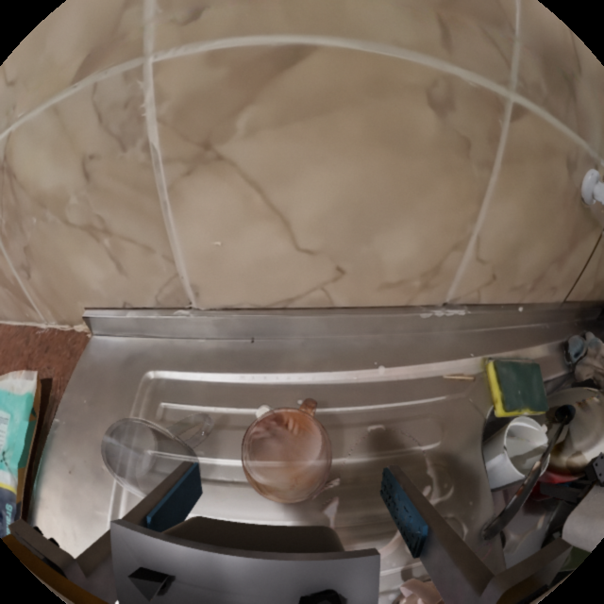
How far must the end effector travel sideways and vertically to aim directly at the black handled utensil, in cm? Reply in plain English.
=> I'd say 24.6 cm right and 11.9 cm down.
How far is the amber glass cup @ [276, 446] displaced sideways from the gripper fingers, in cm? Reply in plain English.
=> About 1.3 cm left.
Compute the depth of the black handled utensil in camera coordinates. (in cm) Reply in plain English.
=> 16.3 cm, roughly.
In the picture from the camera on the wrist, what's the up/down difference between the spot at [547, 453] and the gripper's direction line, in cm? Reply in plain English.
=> About 9.2 cm down.
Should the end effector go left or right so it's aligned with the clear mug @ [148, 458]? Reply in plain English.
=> I'd say left.
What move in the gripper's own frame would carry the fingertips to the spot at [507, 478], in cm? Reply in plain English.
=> 26.6 cm right, 11.7 cm down and 11.3 cm forward to get there.
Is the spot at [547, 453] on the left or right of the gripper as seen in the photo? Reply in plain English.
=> right
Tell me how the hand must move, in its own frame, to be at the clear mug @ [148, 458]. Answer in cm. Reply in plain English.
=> The fingertips will meet the clear mug @ [148, 458] after a gripper-frame move of 10.9 cm left, 1.9 cm down and 4.3 cm forward.
